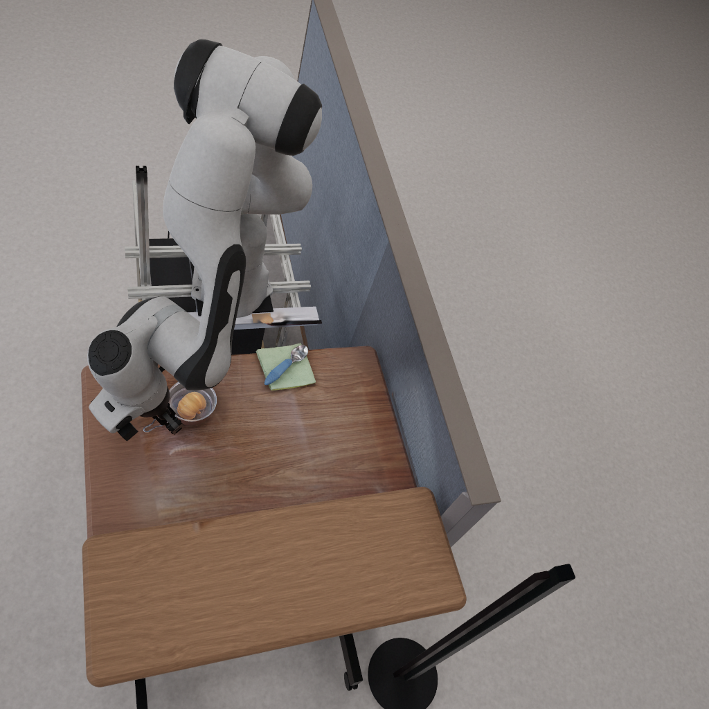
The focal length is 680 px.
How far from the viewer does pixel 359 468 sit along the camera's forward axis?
1.411 m

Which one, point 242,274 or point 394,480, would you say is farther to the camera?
point 394,480

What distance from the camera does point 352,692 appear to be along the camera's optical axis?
69.01 inches

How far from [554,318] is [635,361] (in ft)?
1.148

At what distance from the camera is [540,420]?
2.380 meters

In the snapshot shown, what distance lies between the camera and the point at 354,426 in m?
1.465

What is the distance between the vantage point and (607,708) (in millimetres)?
1873

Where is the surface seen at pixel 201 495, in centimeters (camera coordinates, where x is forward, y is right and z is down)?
(130.3, -29.3, 26.9)

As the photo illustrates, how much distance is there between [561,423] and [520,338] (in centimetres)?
36.9

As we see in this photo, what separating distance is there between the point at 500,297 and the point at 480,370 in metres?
0.382

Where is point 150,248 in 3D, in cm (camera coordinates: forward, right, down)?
(160.6, -47.9, -24.8)

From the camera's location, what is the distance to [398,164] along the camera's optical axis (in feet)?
9.856

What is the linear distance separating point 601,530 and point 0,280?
2099 mm

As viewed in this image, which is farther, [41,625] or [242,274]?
[41,625]

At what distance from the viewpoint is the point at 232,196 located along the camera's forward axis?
3.143ft

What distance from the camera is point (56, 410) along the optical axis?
2005 millimetres

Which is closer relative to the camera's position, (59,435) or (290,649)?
(290,649)
